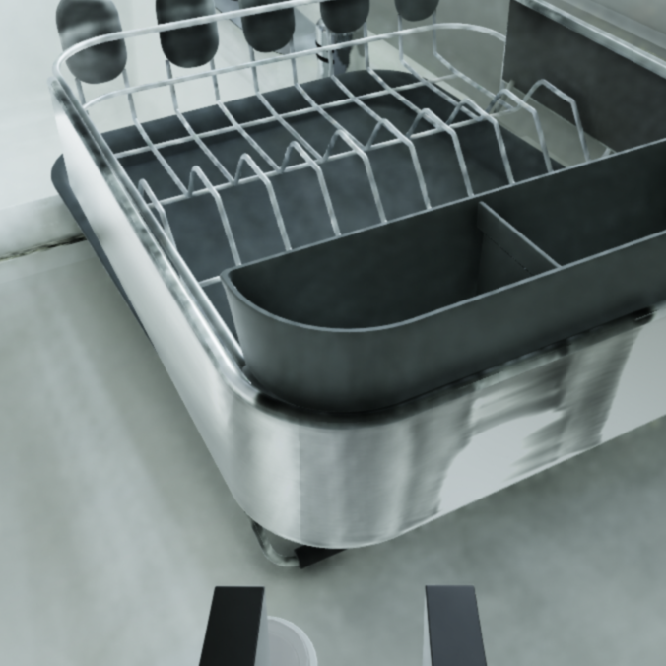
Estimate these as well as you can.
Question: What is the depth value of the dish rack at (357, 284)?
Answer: The dish rack at (357, 284) is at a depth of 293 millimeters.

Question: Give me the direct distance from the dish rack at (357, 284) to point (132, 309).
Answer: Going straight from the dish rack at (357, 284) to point (132, 309) covers 181 millimeters.

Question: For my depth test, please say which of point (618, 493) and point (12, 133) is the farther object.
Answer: Ranking point (618, 493) and point (12, 133) by depth, the farther comes out as point (12, 133).

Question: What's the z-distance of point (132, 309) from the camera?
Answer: The camera is separated from point (132, 309) by 434 millimeters.

